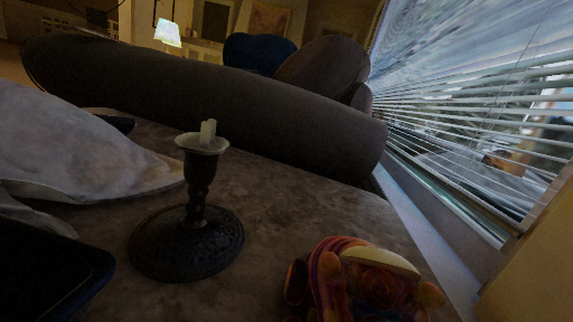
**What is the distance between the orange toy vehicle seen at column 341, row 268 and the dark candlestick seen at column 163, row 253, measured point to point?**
12.9 centimeters

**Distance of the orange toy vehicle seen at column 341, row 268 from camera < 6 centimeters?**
no

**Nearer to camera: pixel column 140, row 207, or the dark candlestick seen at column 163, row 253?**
the dark candlestick seen at column 163, row 253

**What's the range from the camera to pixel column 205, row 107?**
41.9 centimeters

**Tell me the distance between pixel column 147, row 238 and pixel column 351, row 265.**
15.6 centimeters

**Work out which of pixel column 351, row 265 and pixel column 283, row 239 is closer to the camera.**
pixel column 351, row 265

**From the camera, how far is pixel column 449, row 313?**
17.2 centimeters

